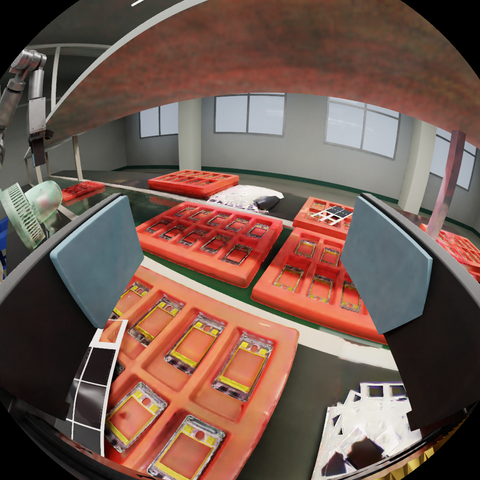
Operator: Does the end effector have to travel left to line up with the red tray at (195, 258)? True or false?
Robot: True
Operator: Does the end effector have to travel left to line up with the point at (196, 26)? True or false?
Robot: True
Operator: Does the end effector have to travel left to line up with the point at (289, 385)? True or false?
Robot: False
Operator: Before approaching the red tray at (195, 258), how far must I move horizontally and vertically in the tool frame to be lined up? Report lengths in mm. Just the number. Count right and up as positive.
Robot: -116, -251
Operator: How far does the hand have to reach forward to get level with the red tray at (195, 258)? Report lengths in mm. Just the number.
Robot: 312
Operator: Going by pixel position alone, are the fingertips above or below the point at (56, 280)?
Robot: Above
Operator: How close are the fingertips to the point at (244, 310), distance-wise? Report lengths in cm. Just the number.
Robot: 32.4
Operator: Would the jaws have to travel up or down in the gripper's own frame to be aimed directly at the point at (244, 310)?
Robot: down
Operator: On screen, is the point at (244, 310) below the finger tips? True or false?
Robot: True
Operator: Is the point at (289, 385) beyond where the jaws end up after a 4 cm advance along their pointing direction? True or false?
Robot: False
